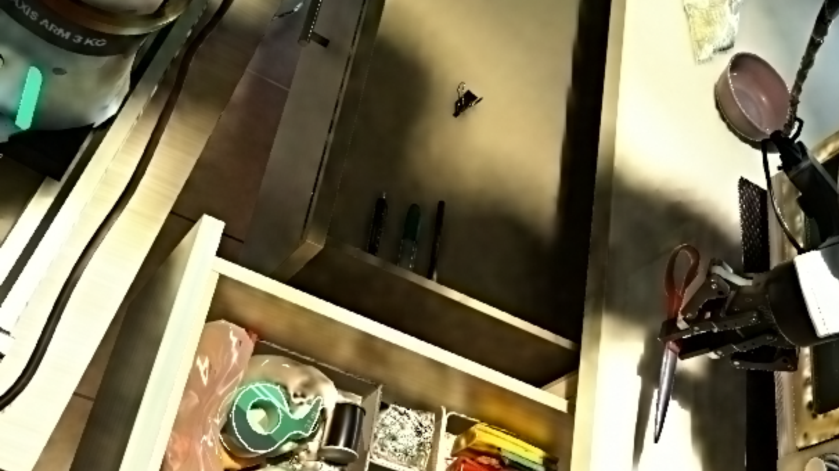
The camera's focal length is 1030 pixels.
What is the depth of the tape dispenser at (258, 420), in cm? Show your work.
Actual size ≈ 7.7 cm
Endpoints: (225, 411), (308, 435)
Size in the image = √((308 - 225)² + (435 - 411)²) = 86 px
Depth = focal length × actual size / size in the image = 1030 × 7.7 / 86 = 92.2 cm
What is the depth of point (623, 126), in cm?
113.6
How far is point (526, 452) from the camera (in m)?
1.065
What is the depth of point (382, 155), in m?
1.203
